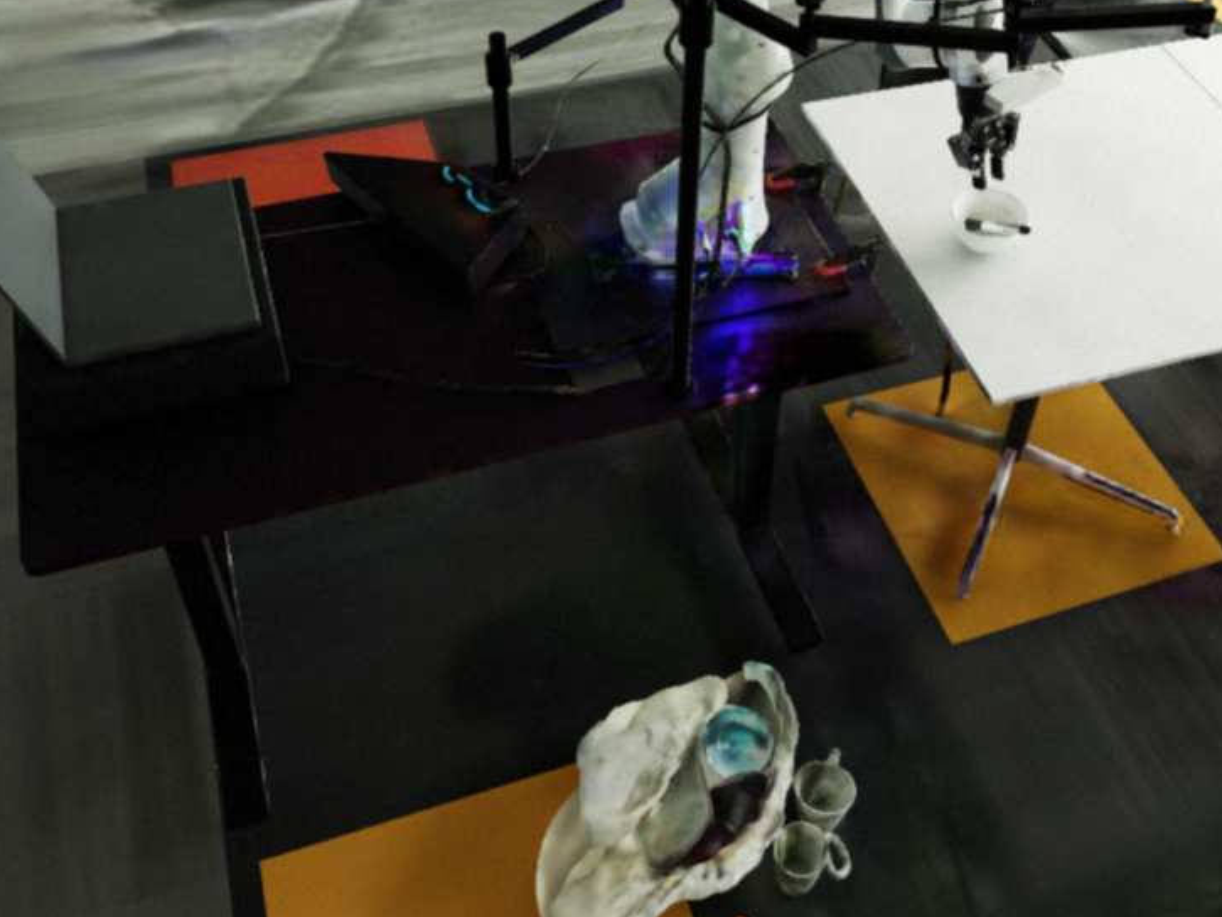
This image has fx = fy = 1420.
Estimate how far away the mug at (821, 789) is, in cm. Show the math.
Real size ≈ 10.1 cm
Endpoints: (809, 763), (837, 823)
Size in pixels = sqrt((837 - 809)^2 + (823 - 763)^2) = 66 px
Depth = focal length * real size / size in pixels = 1420 * 10.1 / 66 = 217.3 cm
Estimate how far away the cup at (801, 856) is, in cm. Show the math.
Real size ≈ 11.1 cm
Endpoints: (775, 867), (841, 840)
Size in pixels = sqrt((841 - 775)^2 + (867 - 840)^2) = 71 px
Depth = focal length * real size / size in pixels = 1420 * 11.1 / 71 = 222.0 cm
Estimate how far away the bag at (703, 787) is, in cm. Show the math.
Real size ≈ 41.5 cm
Endpoints: (541, 849), (793, 754)
Size in pixels = sqrt((793 - 541)^2 + (849 - 754)^2) = 269 px
Depth = focal length * real size / size in pixels = 1420 * 41.5 / 269 = 219.1 cm
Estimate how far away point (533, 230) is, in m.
2.171
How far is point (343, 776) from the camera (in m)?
2.340
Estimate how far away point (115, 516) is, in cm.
174.3
